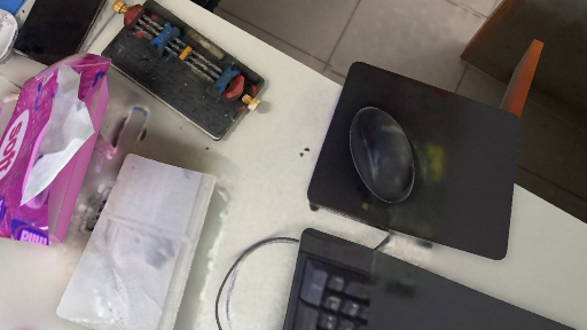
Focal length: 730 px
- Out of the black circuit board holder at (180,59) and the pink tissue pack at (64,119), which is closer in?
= pink tissue pack
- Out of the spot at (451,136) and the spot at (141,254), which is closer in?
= spot at (141,254)
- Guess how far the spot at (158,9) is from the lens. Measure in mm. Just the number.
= 836
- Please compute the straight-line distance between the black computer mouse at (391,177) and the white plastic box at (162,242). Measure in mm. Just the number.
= 260
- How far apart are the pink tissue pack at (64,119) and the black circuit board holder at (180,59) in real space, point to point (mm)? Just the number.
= 178
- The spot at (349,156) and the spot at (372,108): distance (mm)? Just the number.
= 61
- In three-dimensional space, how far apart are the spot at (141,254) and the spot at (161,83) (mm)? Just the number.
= 197
